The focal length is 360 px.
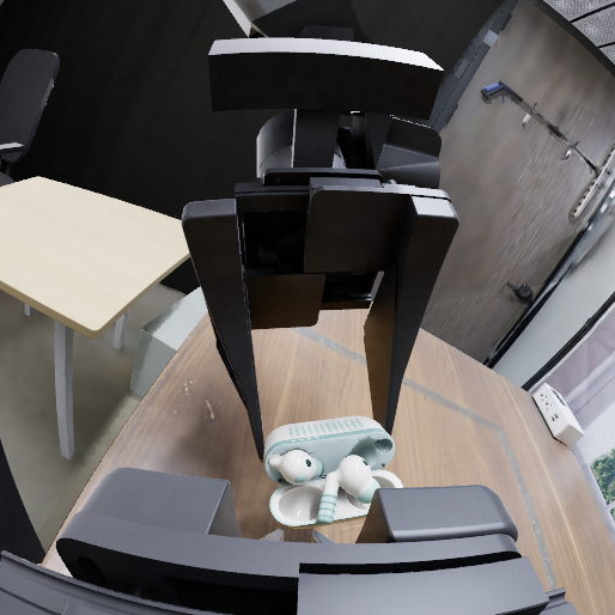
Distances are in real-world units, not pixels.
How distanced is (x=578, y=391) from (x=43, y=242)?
4.534 ft

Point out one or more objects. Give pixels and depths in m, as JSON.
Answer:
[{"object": "earbud", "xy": [357, 482], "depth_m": 0.136}]

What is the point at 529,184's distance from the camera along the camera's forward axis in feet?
5.12

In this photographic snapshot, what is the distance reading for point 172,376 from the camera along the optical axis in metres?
0.29

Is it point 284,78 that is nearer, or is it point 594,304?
point 284,78

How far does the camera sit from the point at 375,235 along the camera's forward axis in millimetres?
158

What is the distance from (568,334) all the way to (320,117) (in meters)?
1.91

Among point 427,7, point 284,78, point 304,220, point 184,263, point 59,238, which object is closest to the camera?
point 284,78

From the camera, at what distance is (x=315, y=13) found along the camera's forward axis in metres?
0.16

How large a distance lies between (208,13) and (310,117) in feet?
6.04

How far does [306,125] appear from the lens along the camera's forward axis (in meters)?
0.15

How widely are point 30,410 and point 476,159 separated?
7.141ft

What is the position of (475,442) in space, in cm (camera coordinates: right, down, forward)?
(22.8, 17.5, 42.4)

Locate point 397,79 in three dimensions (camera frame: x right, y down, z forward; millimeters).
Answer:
(35, -92, 122)

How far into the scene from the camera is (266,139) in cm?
21.5

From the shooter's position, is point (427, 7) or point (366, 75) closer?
point (366, 75)

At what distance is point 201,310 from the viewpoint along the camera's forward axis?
4.566ft

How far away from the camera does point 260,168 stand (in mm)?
207
